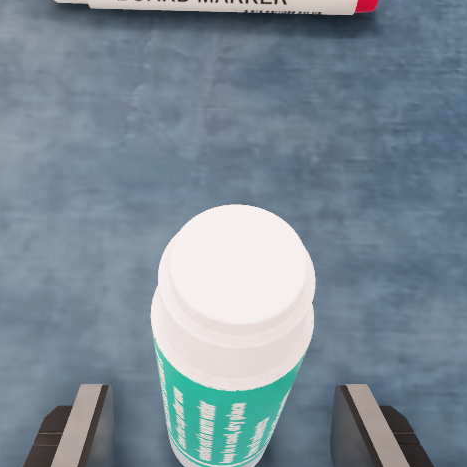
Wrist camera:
how much up/down does the arm need to go, in the gripper's frame, to face point (352, 0) straight on
A: 9.9 cm up
B: 9.9 cm down
Answer: A: 9.9 cm up
please estimate depth for point (352, 0)
A: 15.7 cm
B: 22.4 cm
Answer: B: 22.4 cm
What is the two-direction offset between the gripper axis and point (131, 5)?
A: 3.1 cm to the right, 9.8 cm down
B: 3.1 cm to the left, 9.8 cm up
C: 3.1 cm to the right, 9.8 cm up
D: 3.1 cm to the left, 9.8 cm down
Answer: B: 3.1 cm to the left, 9.8 cm up
Is point (352, 0) left or right of the robot hand?
A: right
B: left
Answer: A: right
Before grasping point (160, 5), what lateral and vertical alignment move is needed?
A: 2.0 cm to the left, 9.8 cm up
B: 2.0 cm to the left, 9.8 cm down
Answer: A: 2.0 cm to the left, 9.8 cm up
How far does the TCP still need to travel forward to reach the level of point (131, 5)?
A: 8.3 cm
B: 12.4 cm
Answer: B: 12.4 cm
How far does the camera sit from point (160, 5)?
A: 74.7 cm
B: 50.3 cm
C: 33.9 cm
D: 22.9 cm
Answer: D: 22.9 cm
